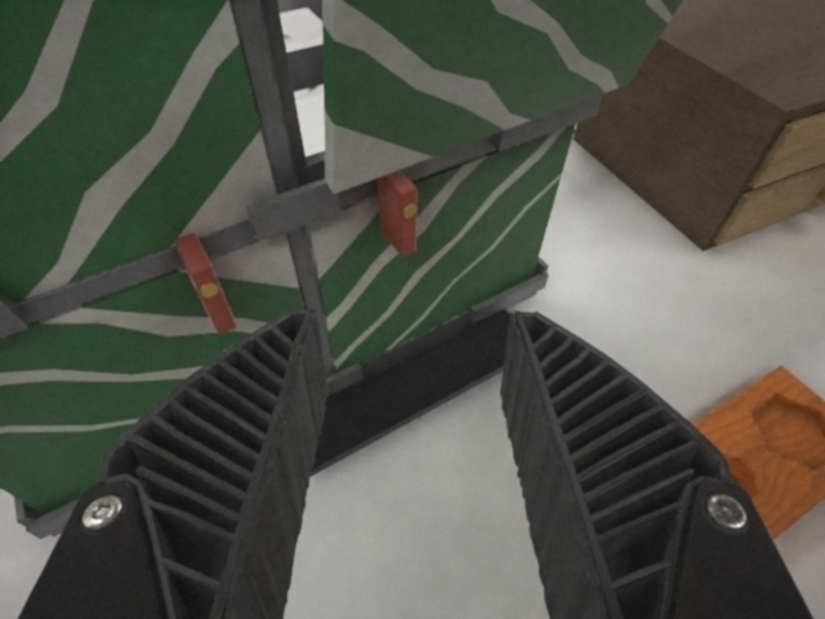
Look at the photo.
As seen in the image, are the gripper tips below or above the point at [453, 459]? above
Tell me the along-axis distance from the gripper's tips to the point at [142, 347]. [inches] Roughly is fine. 3
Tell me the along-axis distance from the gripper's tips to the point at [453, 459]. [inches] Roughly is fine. 4
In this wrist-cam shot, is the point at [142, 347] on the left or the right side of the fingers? left
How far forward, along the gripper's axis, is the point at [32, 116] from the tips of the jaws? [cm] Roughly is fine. 6
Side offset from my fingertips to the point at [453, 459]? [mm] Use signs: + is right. 24
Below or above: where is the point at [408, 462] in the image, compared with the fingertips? below
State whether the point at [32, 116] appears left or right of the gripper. left
